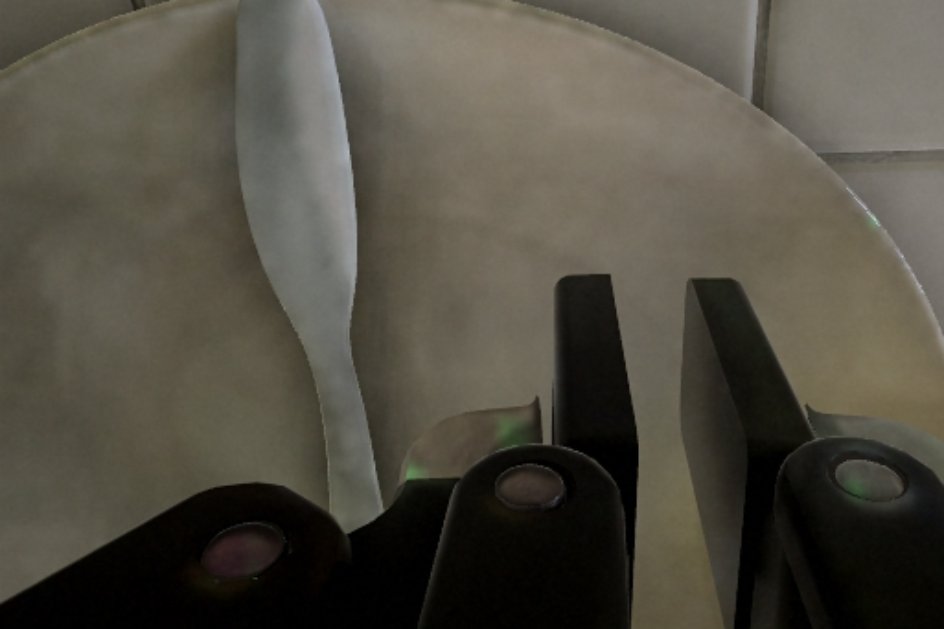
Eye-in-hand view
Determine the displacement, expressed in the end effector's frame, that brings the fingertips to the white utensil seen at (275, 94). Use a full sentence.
The gripper should go 2.1 inches left, 1.0 inches up and 1.1 inches forward.
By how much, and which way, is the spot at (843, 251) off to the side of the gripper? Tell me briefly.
About 1.4 inches right, I think.
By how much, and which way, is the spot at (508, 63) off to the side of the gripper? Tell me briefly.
About 0.7 inches left, I think.
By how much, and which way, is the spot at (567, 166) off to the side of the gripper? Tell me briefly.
About 0.4 inches left, I think.
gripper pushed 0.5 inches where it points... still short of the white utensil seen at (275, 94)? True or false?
true
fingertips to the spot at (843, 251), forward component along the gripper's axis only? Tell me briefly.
Approx. 1.4 inches.
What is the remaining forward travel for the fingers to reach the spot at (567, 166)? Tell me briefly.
About 1.8 inches, forward only.
